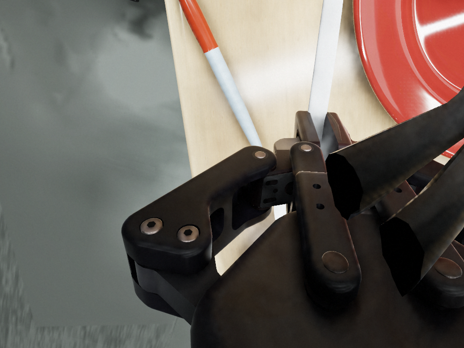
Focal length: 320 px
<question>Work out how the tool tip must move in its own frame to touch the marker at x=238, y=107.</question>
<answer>It's 4.5 cm to the left, 1.9 cm down and 7.2 cm forward.</answer>
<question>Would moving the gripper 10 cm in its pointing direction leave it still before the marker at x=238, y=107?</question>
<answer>Nope</answer>
